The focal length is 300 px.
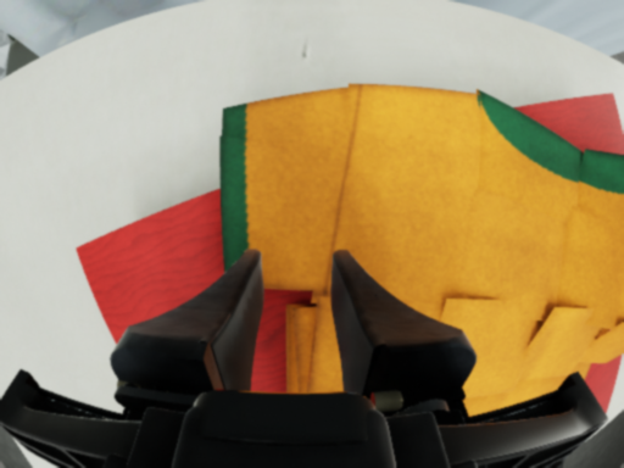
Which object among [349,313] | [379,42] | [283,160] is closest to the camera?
[349,313]

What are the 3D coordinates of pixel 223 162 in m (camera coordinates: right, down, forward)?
(-0.046, -0.037, 0.151)

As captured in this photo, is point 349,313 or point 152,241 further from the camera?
point 152,241

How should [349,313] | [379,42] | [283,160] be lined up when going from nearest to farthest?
[349,313]
[283,160]
[379,42]

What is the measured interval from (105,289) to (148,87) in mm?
171

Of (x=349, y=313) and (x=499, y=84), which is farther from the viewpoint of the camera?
(x=499, y=84)

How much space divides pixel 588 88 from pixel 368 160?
1.261ft

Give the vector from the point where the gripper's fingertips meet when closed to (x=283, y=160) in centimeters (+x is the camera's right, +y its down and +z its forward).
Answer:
(-0.9, -5.3, 3.0)

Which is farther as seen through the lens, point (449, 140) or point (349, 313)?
point (449, 140)

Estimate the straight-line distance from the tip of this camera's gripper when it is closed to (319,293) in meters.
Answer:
0.040

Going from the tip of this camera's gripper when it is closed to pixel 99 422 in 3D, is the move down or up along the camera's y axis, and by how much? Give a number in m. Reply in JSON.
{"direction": "down", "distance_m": 0.019}

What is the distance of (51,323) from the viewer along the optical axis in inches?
9.08

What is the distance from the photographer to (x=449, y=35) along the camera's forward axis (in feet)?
0.759

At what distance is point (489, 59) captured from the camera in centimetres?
23.8

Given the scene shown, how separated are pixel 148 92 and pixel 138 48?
49 millimetres

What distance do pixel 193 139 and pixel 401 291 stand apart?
7.56 inches

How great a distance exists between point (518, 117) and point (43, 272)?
1.399ft

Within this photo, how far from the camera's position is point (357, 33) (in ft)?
0.737

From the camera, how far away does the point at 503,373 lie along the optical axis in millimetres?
173

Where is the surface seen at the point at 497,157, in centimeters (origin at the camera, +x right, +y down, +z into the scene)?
(11.5, -4.7, 16.0)

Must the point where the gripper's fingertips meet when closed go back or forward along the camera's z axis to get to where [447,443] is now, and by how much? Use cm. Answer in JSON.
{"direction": "back", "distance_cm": 8.9}

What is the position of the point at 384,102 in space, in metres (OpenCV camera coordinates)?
(0.040, -0.072, 0.154)

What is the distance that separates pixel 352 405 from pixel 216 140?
0.233 m

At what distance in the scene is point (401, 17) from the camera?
0.225m

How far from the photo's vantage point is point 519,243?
16.1cm

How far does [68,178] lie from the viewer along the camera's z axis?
0.216 metres

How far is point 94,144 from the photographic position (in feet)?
0.706
